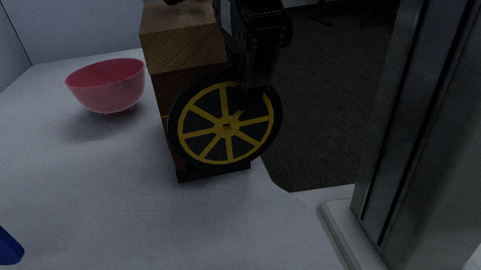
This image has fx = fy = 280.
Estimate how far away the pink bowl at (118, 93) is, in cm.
48.4
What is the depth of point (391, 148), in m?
0.556
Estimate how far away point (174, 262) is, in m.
0.281
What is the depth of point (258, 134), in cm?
23.9
